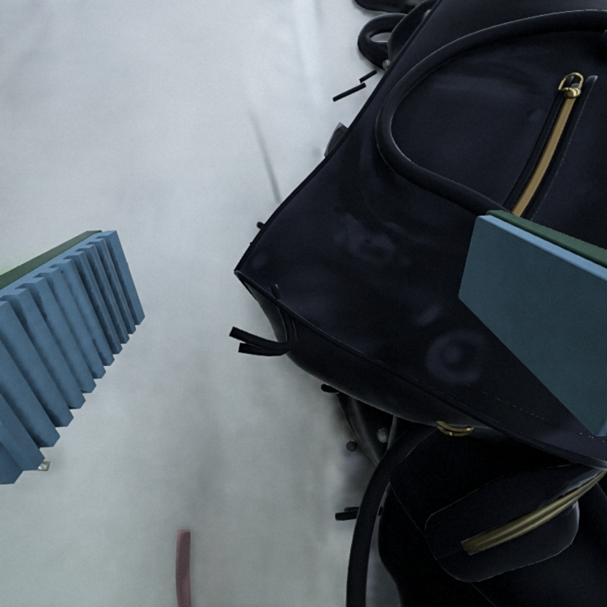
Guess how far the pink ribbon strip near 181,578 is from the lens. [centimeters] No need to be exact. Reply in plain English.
I'd estimate 24 cm.

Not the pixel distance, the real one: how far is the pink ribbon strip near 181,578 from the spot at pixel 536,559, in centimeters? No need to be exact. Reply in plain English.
That's roughly 24 cm.

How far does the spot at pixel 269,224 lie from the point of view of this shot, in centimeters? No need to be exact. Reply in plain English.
22 cm from the camera.

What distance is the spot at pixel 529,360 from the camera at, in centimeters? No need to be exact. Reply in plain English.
It's about 6 cm away.

